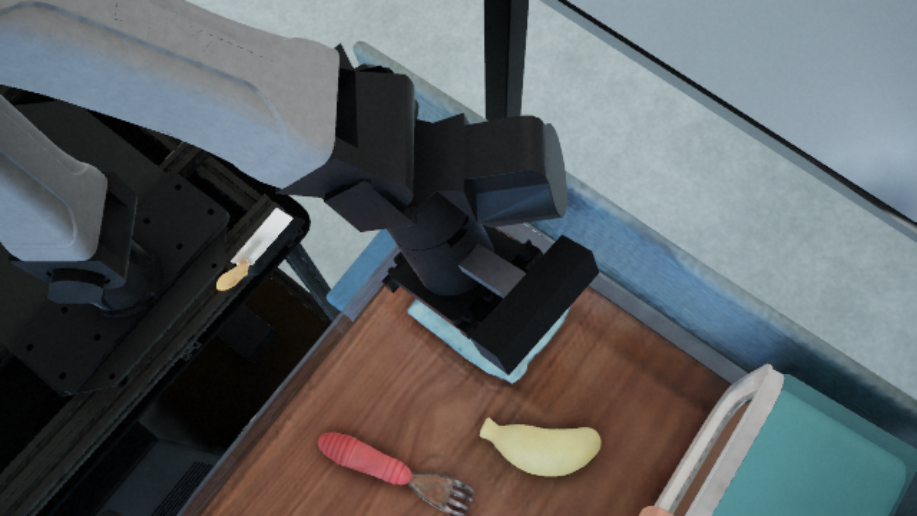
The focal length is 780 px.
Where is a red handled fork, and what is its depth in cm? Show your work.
Position in the image: (390, 467)
Endpoints: (319, 436), (451, 496)
Span in pixels = √((451 − 319)² + (496 − 436)²) = 145 px
True span ≈ 11.7 cm
Distance from the camera = focal length × true span / span in pixels = 780 × 11.7 / 145 = 62.9 cm
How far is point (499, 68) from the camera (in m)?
1.028
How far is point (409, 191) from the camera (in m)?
0.419
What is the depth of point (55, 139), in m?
0.730
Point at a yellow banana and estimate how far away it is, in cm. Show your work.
Position in the image: (570, 443)
Endpoints: (493, 444), (596, 454)
Span in pixels = √((596 − 493)² + (454 − 444)²) = 103 px
True span ≈ 8.1 cm
Distance from the camera = focal length × true span / span in pixels = 780 × 8.1 / 103 = 61.3 cm
